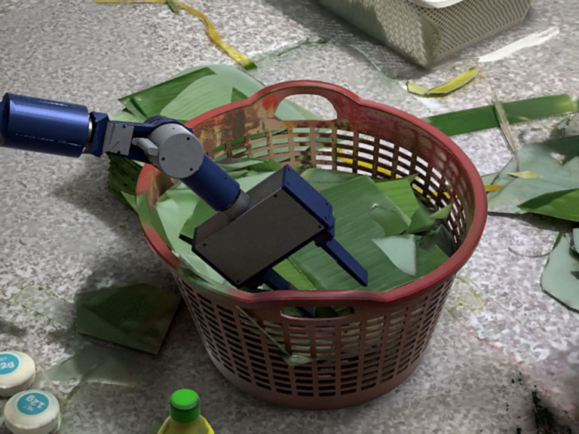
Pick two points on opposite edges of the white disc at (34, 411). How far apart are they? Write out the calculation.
Real span ≈ 7.0 cm
Opposite edges: (3, 411), (59, 411)
Apparent span = 59 - 3 = 56 px
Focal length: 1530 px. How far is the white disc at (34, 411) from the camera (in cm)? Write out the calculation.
Distance = focal length * real span / apparent span = 1530 * 7.0 / 56 = 191.2 cm
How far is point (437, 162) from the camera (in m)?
2.10
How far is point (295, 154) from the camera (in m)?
2.19
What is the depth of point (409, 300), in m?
1.84
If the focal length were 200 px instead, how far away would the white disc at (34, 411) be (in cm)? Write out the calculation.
Distance = focal length * real span / apparent span = 200 * 7.0 / 56 = 25.0 cm
